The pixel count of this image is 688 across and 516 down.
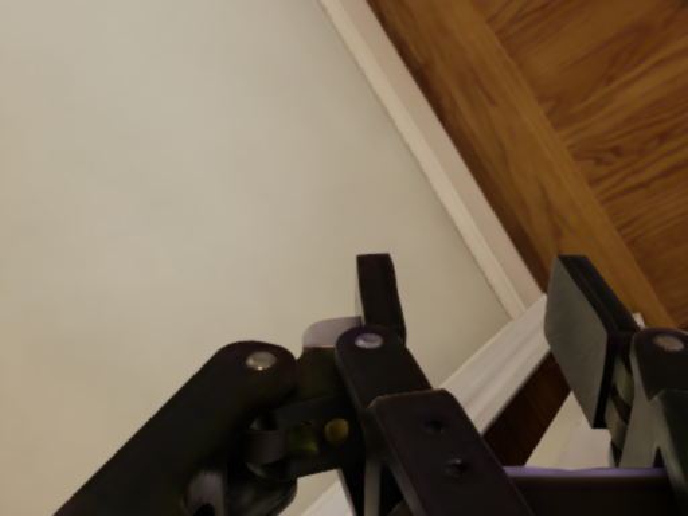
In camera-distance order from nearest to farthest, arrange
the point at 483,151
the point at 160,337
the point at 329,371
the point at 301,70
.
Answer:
the point at 329,371, the point at 160,337, the point at 301,70, the point at 483,151

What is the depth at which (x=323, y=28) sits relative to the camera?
101.1 centimetres

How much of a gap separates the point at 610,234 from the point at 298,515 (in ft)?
2.241

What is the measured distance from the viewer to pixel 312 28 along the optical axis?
98.5 centimetres

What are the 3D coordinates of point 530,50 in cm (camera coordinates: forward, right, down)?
(104.3, 26.6, -29.6)

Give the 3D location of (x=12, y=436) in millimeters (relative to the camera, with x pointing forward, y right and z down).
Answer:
(415, -188, 101)

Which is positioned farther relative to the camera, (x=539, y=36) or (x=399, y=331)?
(x=539, y=36)

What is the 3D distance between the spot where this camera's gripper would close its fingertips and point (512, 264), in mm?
924

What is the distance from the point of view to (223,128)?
0.718 m

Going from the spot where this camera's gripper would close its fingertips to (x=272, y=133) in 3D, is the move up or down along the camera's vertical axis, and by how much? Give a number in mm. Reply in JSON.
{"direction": "up", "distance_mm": 141}

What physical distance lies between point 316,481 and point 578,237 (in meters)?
0.642

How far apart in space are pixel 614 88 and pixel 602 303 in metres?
0.943

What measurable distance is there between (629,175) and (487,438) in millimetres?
480

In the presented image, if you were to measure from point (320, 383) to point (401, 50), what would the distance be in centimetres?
107.8

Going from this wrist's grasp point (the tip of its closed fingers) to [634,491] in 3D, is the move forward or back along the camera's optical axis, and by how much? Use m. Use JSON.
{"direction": "back", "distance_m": 0.077}

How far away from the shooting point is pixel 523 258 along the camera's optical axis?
1.109 meters

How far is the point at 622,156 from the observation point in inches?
39.79

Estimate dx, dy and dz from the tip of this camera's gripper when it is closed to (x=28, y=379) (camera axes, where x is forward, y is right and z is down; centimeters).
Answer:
(26.8, -21.8, 6.4)

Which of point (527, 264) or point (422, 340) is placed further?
point (527, 264)

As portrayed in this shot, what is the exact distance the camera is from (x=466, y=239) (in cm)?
101.0

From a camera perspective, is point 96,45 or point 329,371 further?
point 96,45

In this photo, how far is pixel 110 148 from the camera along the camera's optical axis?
0.588 meters

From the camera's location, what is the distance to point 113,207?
1.833 ft

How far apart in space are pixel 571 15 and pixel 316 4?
0.355 meters

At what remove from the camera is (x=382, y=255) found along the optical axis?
16.4 centimetres

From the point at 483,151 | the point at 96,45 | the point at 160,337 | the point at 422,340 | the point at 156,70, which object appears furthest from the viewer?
the point at 483,151

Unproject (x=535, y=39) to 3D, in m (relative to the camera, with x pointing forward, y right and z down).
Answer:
(1.037, 0.272, -0.310)
